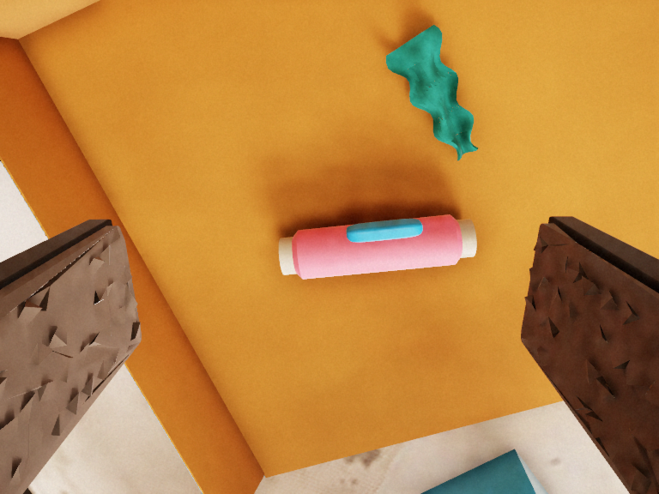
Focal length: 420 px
Input: How far off is the teal fabric scrap at (420,64) from the pink thread spool at (391,248) (metres)?
Output: 0.054 metres
Input: depth of the spot at pixel (451,63)
(Unit: metres)
Output: 0.127 metres
Input: How far away from the viewer does the pink thread spool at (391,248) sit (metres)?
Output: 0.131 metres
Input: Compared with the spot at pixel (251,490), is the teal fabric scrap at (420,64) farther from the camera? Reply YES or NO.
Output: NO
Input: Could you check which is nearer to the camera, the spot at pixel (585,336) or the spot at pixel (16,225)?
Output: The spot at pixel (585,336)
Input: At what distance from the camera does the spot at pixel (371,392) appear (metres)?
Output: 0.171 metres
Input: Can you tell how far the spot at pixel (517,10) is from the camera (metres)?
Output: 0.121 metres
Input: Measure the spot at pixel (396,111) to the spot at pixel (451,63), straight line. (Unit: metres)
Output: 0.021 metres
